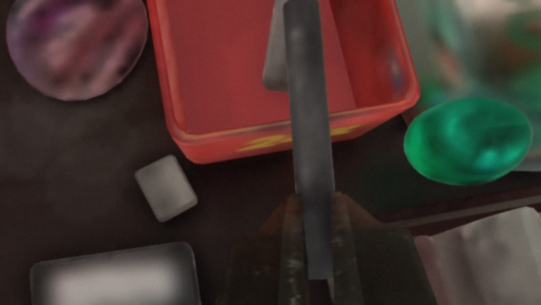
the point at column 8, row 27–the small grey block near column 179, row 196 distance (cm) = 11
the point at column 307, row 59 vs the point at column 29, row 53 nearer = point at column 307, row 59
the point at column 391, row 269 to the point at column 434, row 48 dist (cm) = 13
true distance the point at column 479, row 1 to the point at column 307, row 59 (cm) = 9
